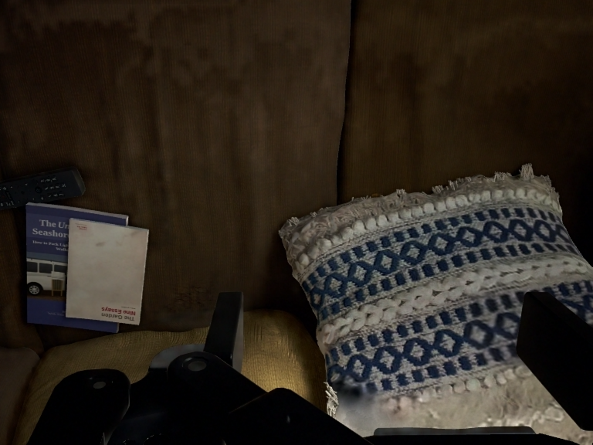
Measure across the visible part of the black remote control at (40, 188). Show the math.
True size: about 4.7 cm
Endpoints: (38, 173), (43, 202)
Apparent size = sqrt((43 - 38)^2 + (202 - 173)^2) = 29 px
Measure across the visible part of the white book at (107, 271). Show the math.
True size: about 12.4 cm
Endpoints: (68, 267), (144, 275)
Apparent size = sqrt((144 - 68)^2 + (275 - 267)^2) = 76 px
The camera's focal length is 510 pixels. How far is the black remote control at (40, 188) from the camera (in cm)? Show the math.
Distance = focal length * true size / apparent size = 510 * 4.7 / 29 = 82.7 cm
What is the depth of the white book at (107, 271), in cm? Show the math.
Distance = focal length * true size / apparent size = 510 * 12.4 / 76 = 83.2 cm
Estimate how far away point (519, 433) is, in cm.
9.3
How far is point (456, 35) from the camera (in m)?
0.769
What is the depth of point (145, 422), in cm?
10.0
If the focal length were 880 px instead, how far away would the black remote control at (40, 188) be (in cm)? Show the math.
Distance = focal length * true size / apparent size = 880 * 4.7 / 29 = 142.6 cm
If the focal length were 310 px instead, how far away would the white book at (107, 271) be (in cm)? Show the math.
Distance = focal length * true size / apparent size = 310 * 12.4 / 76 = 50.6 cm
